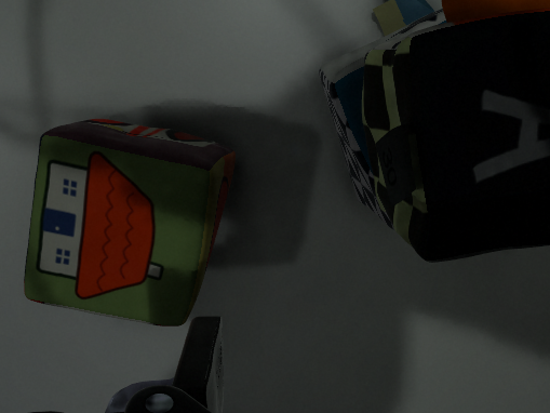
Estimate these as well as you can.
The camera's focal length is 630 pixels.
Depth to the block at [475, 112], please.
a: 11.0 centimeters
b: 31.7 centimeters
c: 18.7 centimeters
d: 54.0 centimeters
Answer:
c
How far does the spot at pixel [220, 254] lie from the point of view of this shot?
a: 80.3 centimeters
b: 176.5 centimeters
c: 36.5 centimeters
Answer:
c
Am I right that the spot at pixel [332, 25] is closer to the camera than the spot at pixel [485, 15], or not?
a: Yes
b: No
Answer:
b
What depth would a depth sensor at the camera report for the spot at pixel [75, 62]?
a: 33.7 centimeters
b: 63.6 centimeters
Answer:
a
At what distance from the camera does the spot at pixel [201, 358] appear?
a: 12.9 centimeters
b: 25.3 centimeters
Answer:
a
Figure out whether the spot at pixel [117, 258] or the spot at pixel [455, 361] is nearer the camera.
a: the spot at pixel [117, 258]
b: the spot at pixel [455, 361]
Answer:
a
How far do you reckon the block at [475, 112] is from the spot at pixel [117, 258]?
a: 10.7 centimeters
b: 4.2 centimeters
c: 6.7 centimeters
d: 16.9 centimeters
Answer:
d
